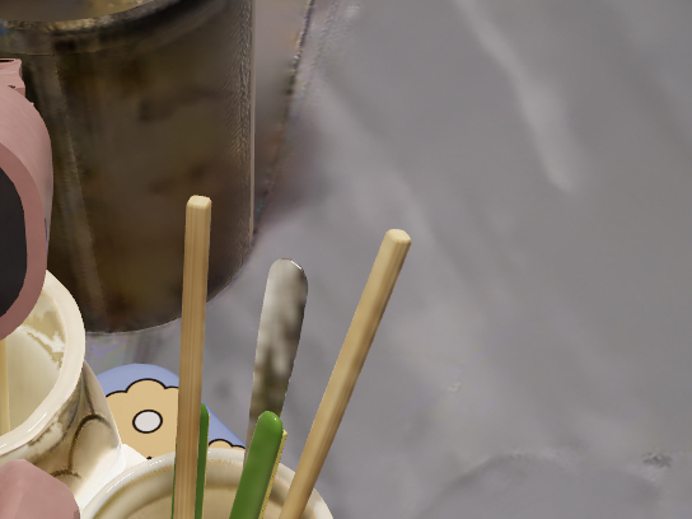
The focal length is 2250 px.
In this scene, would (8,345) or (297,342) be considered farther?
(8,345)

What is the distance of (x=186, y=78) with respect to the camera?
4.595 feet

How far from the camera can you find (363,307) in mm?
629

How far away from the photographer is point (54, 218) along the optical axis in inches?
57.98

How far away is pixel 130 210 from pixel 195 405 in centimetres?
83.3

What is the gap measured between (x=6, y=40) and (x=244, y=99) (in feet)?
0.67

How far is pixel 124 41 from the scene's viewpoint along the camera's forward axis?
1341mm

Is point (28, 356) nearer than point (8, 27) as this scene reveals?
Yes

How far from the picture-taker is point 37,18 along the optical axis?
59.60 inches

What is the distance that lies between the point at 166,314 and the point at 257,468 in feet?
2.99

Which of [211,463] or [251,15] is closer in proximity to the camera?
[211,463]

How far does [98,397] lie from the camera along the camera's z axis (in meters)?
0.69

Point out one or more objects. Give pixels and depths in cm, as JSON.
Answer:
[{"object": "wooden chopstick", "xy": [291, 514], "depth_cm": 66.2}, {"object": "long silver spoon", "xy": [280, 284], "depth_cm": 64.5}]

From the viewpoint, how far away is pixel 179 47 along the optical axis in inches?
54.19

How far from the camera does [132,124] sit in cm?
140.5

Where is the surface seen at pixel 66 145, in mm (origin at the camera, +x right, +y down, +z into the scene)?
(-176, -72, 1411)

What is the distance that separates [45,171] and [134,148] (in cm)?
97.7

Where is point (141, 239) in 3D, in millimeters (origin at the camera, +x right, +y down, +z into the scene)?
(-136, -13, 1495)
